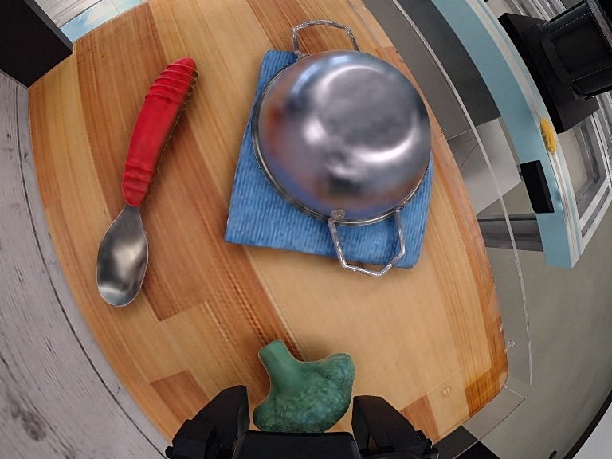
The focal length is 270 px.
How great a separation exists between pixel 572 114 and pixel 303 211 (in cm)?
33.0

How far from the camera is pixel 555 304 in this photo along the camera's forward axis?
869mm

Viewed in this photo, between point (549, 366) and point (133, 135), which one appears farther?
point (549, 366)

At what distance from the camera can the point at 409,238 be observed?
5.44 inches

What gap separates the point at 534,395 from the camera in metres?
0.874

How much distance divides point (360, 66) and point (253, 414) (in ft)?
0.548

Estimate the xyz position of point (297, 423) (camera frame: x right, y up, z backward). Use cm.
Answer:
(-0.3, -7.8, -9.1)

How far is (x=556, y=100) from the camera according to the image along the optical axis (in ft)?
0.568

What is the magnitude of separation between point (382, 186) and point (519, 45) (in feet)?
0.879

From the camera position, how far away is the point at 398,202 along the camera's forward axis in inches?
4.99

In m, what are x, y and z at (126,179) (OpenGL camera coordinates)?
(-0.087, 0.024, -0.111)

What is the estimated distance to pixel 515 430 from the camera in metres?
0.865

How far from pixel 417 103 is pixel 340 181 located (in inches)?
2.09

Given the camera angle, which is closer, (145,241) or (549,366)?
(145,241)

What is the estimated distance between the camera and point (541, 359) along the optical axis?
0.865m

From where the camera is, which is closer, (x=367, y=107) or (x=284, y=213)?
(x=367, y=107)

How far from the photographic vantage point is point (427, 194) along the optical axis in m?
0.140
